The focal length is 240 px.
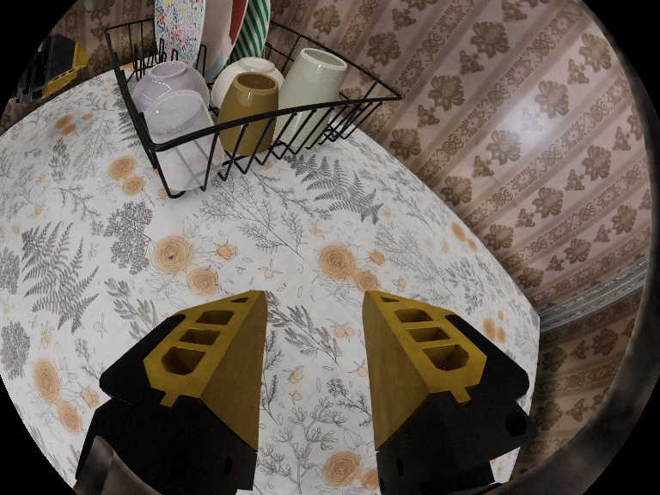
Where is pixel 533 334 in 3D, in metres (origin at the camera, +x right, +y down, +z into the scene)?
(0.444, 0.190, 0.377)

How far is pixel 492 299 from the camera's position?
360 millimetres

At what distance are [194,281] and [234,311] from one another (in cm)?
15.7

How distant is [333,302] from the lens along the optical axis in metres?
0.244

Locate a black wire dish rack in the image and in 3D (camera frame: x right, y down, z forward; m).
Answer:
(143, 131), at (-0.119, -0.074, 0.111)

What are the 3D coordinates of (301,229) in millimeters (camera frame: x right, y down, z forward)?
(-32, -20, 270)

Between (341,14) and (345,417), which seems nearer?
(345,417)

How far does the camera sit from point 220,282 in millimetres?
208

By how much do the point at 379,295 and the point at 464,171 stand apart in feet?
1.408

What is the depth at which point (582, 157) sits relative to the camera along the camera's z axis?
0.780ft

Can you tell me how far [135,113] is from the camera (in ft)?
0.378

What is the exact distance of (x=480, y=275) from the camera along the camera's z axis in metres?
0.374

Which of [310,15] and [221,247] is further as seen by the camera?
[310,15]

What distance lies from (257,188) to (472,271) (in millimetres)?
360

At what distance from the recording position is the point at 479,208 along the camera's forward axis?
429 millimetres

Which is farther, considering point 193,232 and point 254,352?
point 193,232

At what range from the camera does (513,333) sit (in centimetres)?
34.7

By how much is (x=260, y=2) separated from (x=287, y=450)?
0.529 meters
